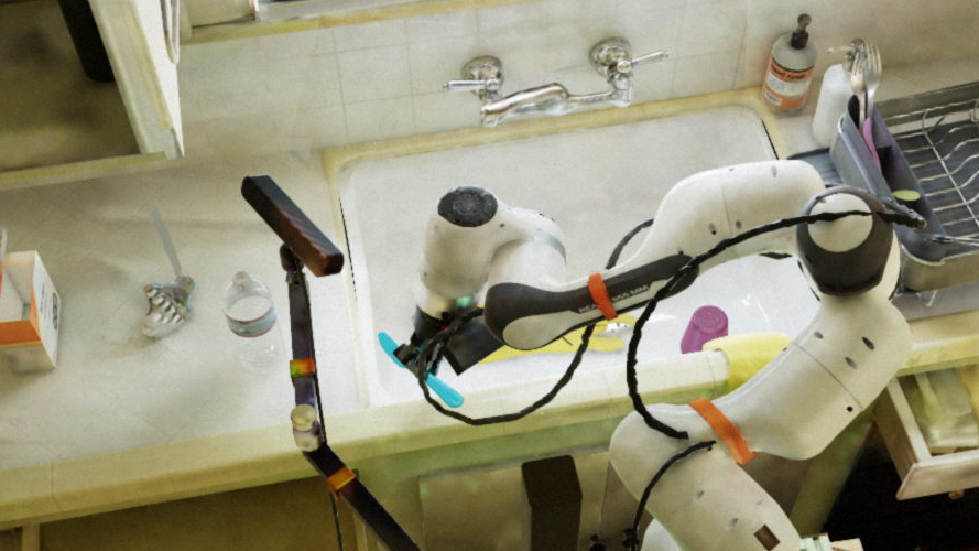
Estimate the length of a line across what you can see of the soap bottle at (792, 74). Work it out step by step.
Physical size: about 7.4 cm
Edge pixels: (767, 68), (811, 79)
Size in pixels = sqrt((811 - 767)^2 + (79 - 68)^2) = 45 px
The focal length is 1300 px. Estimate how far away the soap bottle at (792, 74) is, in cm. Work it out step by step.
Depth = focal length * physical size / size in pixels = 1300 * 7.4 / 45 = 213.8 cm
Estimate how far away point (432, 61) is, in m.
2.010
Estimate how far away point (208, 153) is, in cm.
208.0
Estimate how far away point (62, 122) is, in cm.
165.0
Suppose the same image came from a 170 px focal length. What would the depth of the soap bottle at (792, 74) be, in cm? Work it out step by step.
Depth = focal length * physical size / size in pixels = 170 * 7.4 / 45 = 28.0 cm
